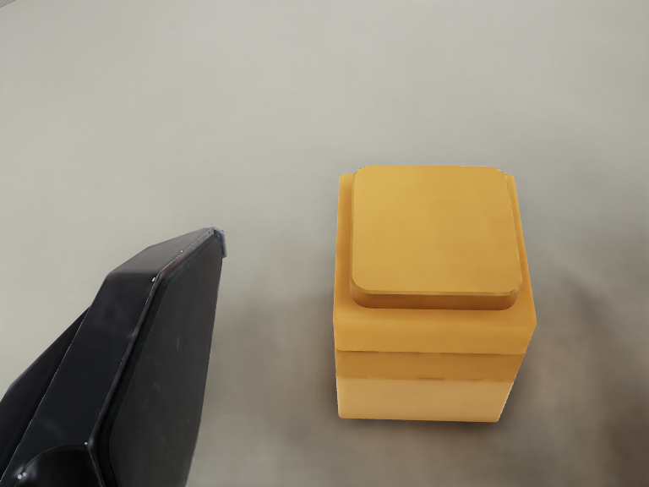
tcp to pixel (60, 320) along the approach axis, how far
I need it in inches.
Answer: Around 1.0 in forward.
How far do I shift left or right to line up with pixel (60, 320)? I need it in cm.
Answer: Probably 8.1 cm left.
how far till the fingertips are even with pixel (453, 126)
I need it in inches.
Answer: 3.4 in in the pointing direction.
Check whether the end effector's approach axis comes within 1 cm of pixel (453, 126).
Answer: no
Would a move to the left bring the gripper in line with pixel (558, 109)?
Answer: no
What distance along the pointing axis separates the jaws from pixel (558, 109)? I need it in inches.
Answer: Estimated 3.6 in.
